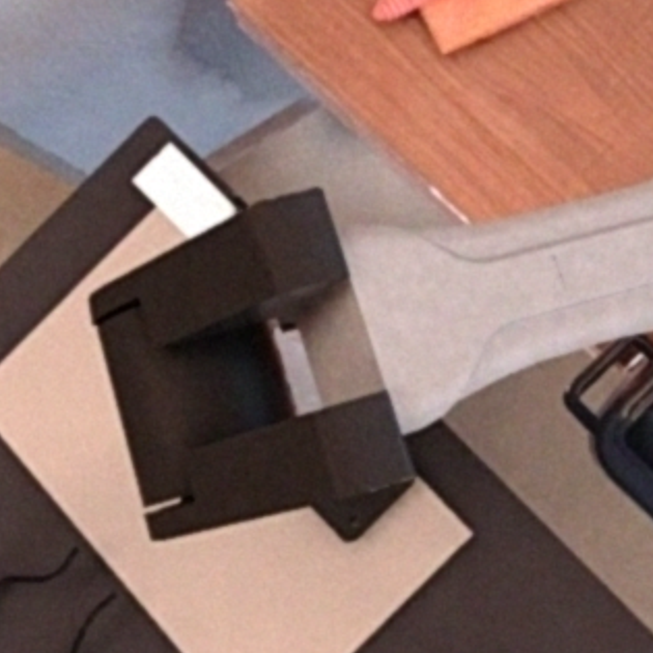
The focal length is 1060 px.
Operator: What's the z-distance of pixel (467, 540) from the camera? No need to be exact. Don't use digits.
Robot: seventy-six centimetres
Operator: quick q: pixel (428, 558) farther from cam than pixel (595, 492)? Yes or no?
Robot: no
Operator: how far away is pixel (428, 558) from pixel (98, 374)
No need to be exact. Don't use digits.
Robot: twenty-seven centimetres
